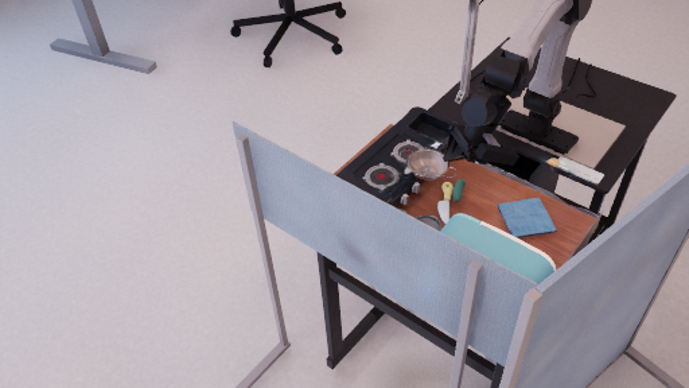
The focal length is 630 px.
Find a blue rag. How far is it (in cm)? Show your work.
Pixel: (526, 218)
Edges: (504, 222), (549, 214)
Apparent size = √((549 − 504)² + (222 − 214)²) = 46 px
True size ≈ 10.7 cm
Depth = focal length × true size / apparent size = 630 × 10.7 / 46 = 146.5 cm
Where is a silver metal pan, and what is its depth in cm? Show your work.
Pixel: (427, 162)
Edges: (406, 165), (449, 165)
Apparent size = 449 − 406 = 43 px
True size ≈ 9.9 cm
Depth = focal length × true size / apparent size = 630 × 9.9 / 43 = 145.0 cm
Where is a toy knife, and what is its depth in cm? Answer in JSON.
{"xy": [444, 216], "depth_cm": 147.8}
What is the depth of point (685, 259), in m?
2.255
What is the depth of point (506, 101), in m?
1.315
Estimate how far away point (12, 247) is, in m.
2.430
